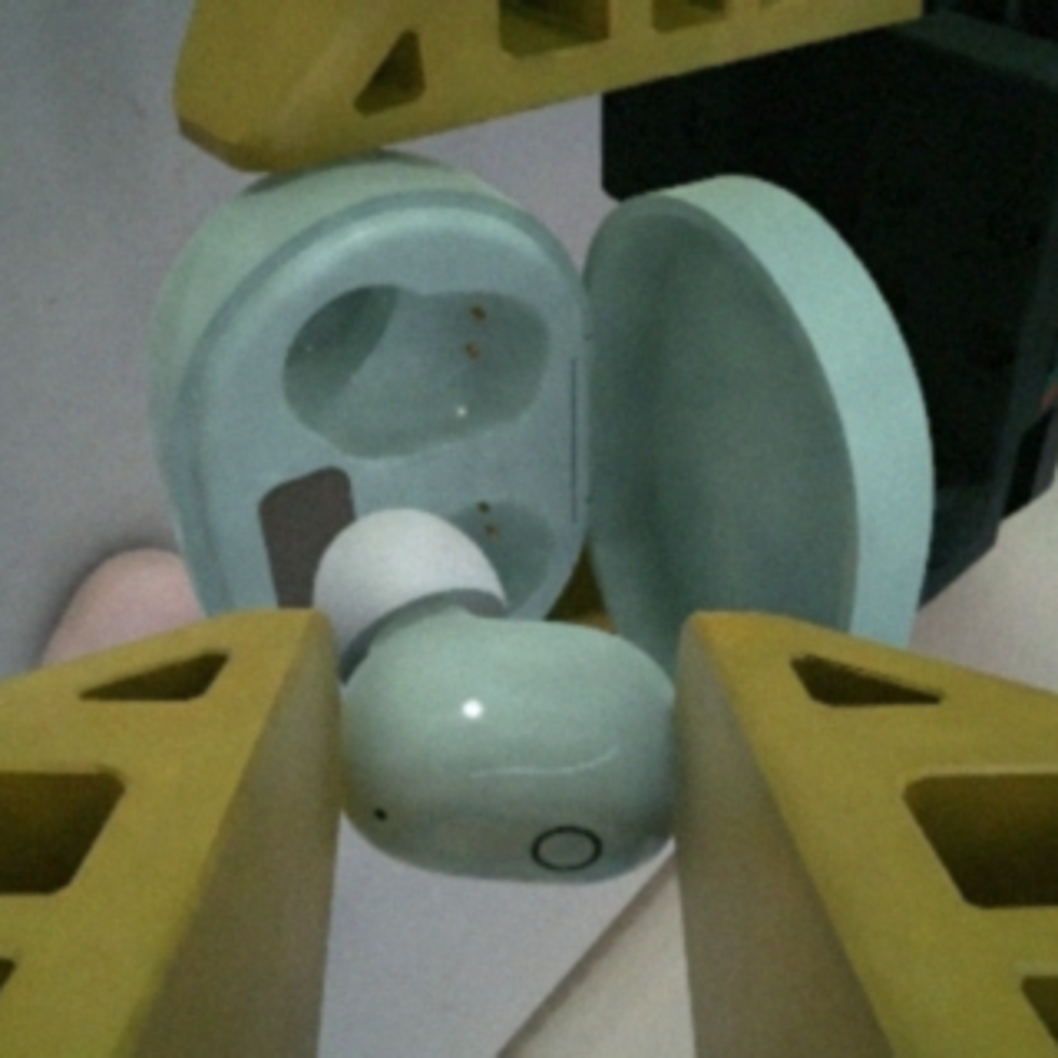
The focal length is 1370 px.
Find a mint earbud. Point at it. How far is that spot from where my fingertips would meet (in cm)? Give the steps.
Where the fingertips would meet: pixel (506, 669), depth ≈ 8.2 cm
Mint earbud: pixel (514, 725), depth ≈ 7.6 cm
Ahead = object depth − fingertip depth = 7.6 − 8.2 = -0.6 cm
Right of the fingertips ≈ 0.0 cm
Down from the fingertips ≈ 0.3 cm
Straight-line distance = √(ahead² + right² + down²) = √((-0.6)² + 0.0² + 0.3²) = 0.7 cm
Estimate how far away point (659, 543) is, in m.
0.15
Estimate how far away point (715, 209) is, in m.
0.10
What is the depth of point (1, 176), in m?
0.32
